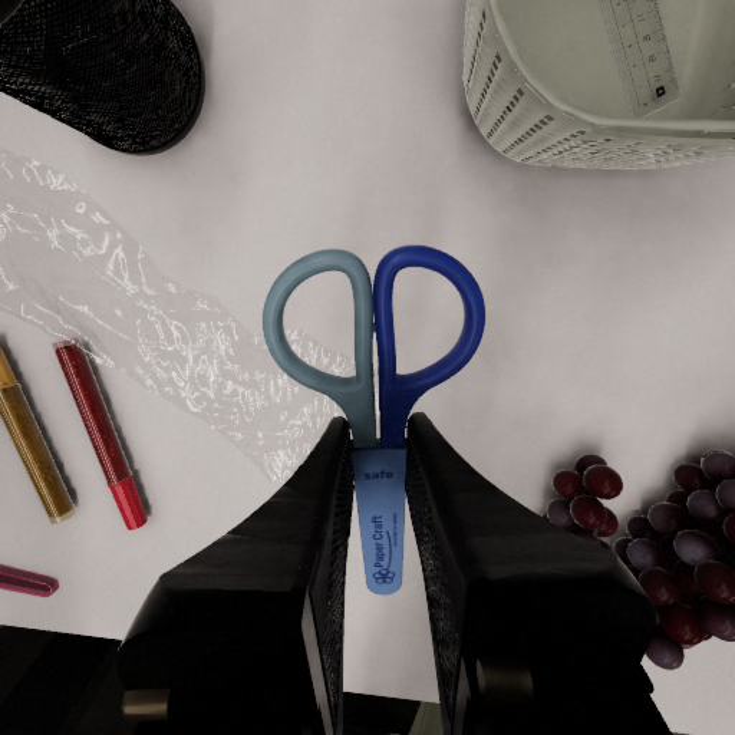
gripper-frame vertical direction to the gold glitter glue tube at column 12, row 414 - Down.
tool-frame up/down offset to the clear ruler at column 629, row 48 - Up 139 mm.
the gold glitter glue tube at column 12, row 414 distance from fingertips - 254 mm.
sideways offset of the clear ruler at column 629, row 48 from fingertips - Right 135 mm.
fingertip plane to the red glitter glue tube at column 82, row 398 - 105 mm.
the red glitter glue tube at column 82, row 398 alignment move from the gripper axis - Left 179 mm and down 45 mm.
